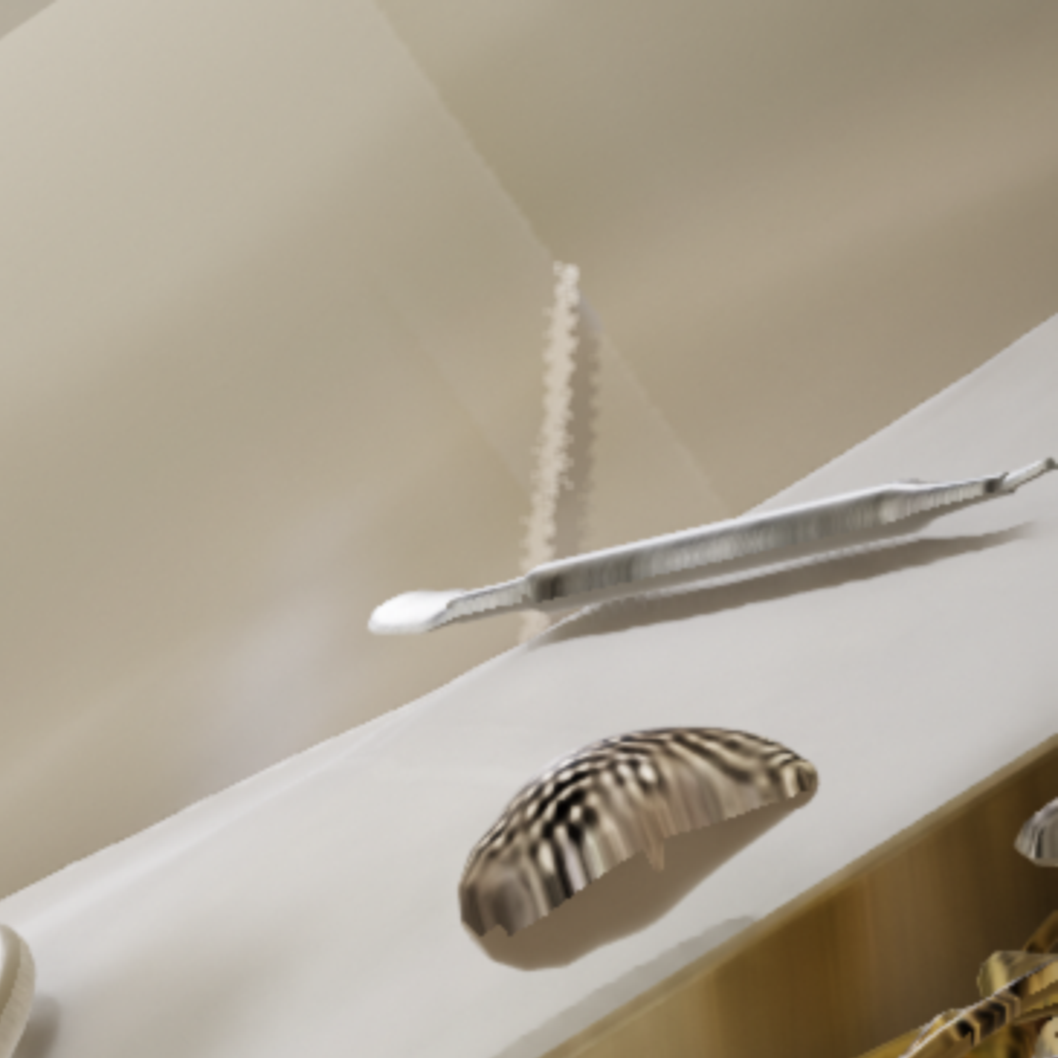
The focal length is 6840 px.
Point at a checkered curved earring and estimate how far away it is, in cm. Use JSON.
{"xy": [601, 873], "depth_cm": 53.7}
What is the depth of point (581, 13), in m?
1.247
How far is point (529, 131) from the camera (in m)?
1.168
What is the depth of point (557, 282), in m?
1.030
